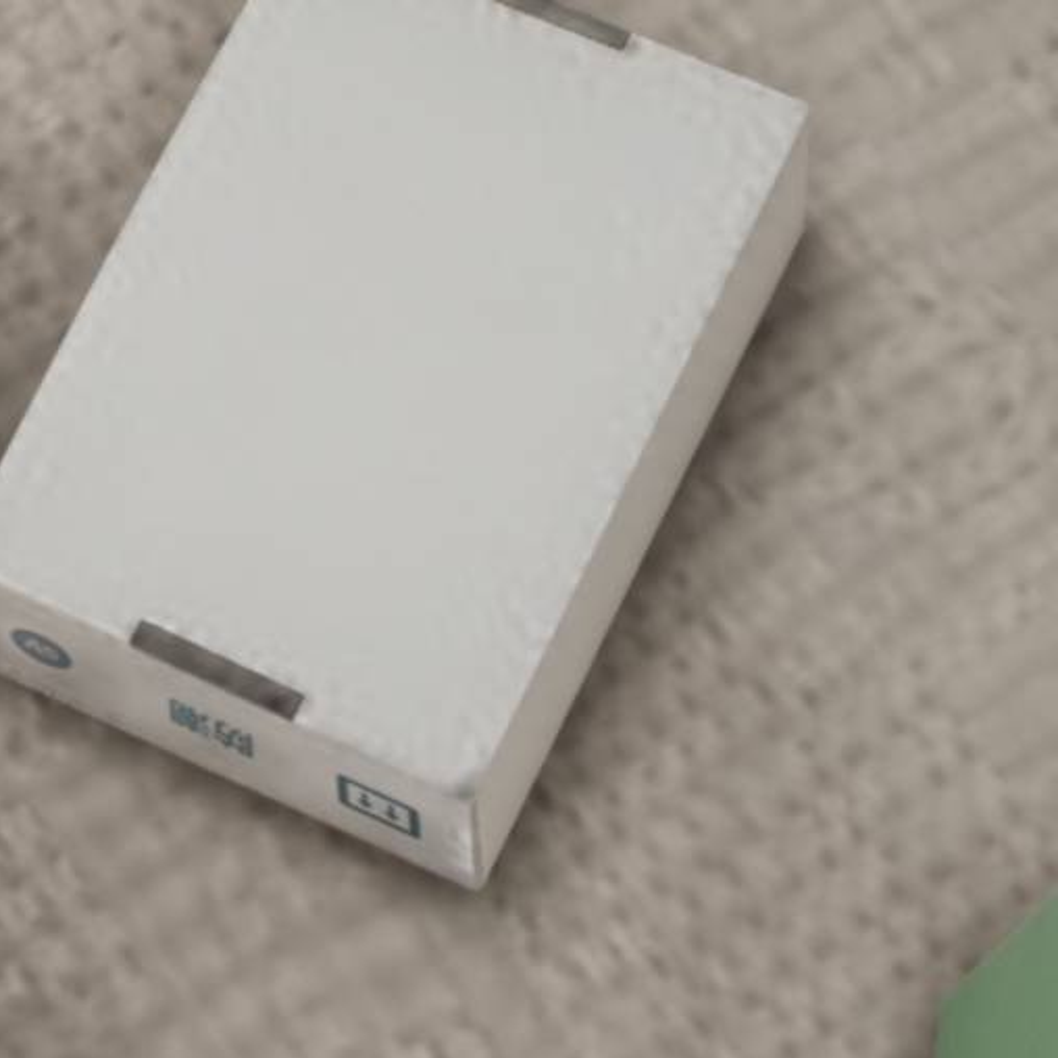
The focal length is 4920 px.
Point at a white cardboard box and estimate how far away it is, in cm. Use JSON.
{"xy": [342, 598], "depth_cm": 75.6}
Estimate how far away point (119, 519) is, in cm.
76.4
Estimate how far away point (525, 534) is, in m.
0.759
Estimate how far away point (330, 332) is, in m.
0.774
